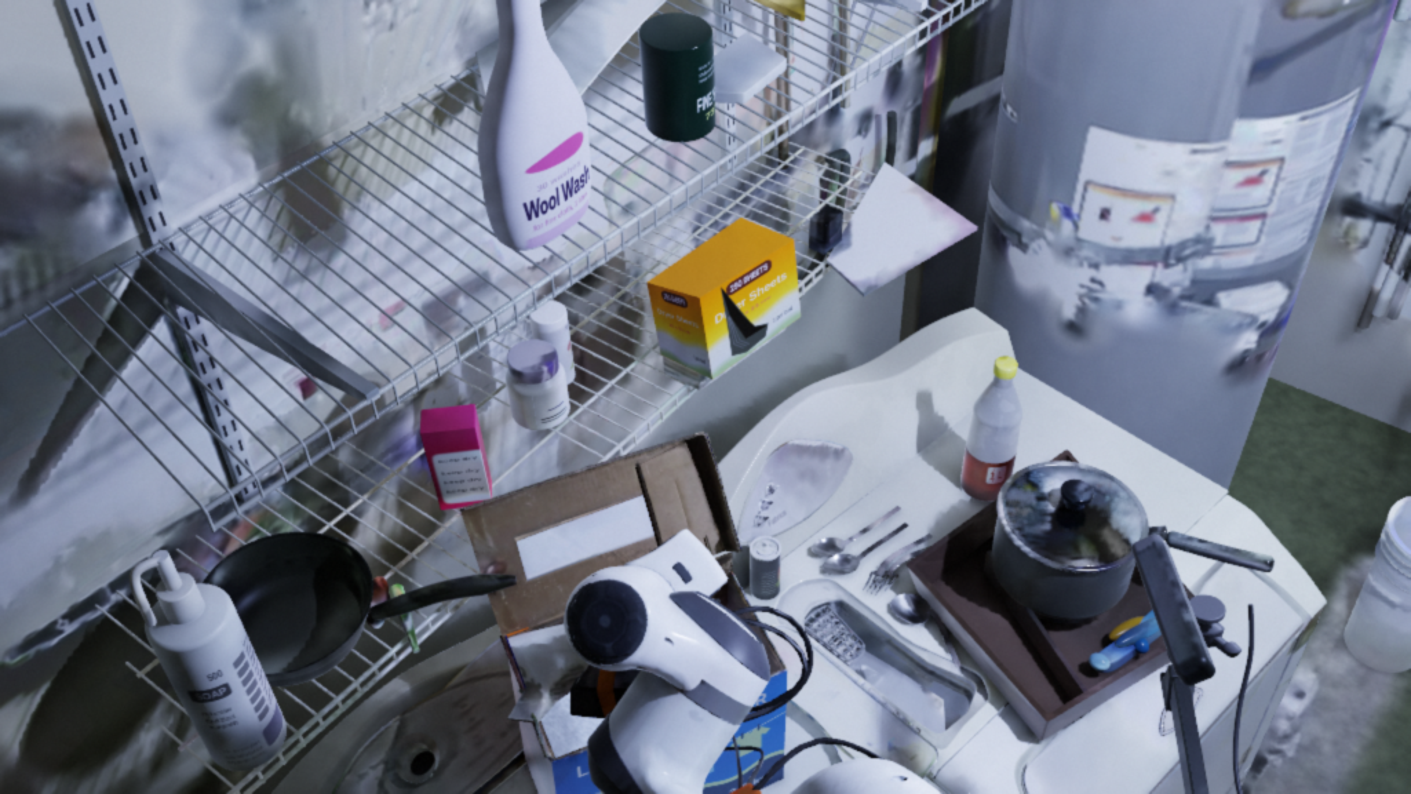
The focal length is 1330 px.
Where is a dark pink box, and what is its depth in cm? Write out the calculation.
Location: (454, 469)
Opposite edges: (427, 462), (484, 449)
Apparent size = √((484 − 427)² + (462 − 449)²) = 58 px
True size ≈ 6.8 cm
Depth = focal length × true size ÷ apparent size = 1330 × 6.8 ÷ 58 = 155.9 cm
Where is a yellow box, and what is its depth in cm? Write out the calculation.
Location: (748, 294)
Opposite edges: (658, 345), (795, 251)
Apparent size = √((795 − 658)² + (345 − 251)²) = 166 px
True size ≈ 21.7 cm
Depth = focal length × true size ÷ apparent size = 1330 × 21.7 ÷ 166 = 173.9 cm
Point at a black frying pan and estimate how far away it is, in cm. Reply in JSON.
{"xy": [307, 587], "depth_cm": 151.7}
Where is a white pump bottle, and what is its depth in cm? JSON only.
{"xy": [247, 713], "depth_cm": 129.7}
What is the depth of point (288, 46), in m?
1.390
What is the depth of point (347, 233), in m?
1.566
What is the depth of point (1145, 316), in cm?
234.2
